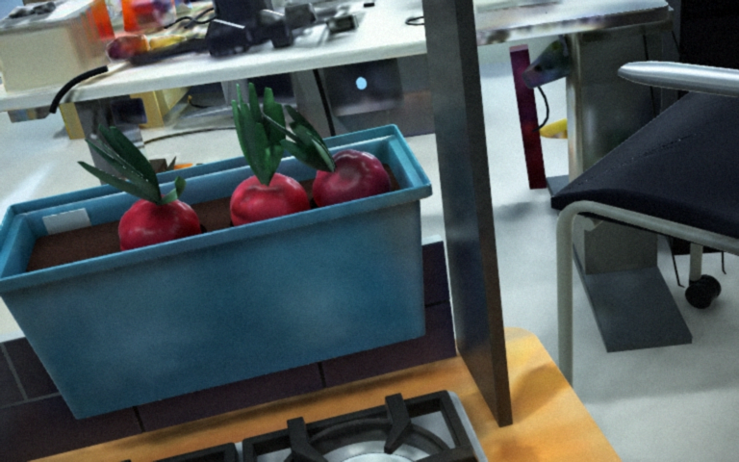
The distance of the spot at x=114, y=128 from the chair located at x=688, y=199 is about 75.1 centimeters.
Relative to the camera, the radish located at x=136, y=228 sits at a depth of 47.6 centimeters.
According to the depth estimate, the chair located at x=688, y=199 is 97.2 centimeters from the camera.
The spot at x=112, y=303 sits 47.1 centimeters from the camera.
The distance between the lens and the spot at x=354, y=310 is 51.3 centimeters.
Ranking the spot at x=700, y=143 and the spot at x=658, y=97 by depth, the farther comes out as the spot at x=658, y=97.
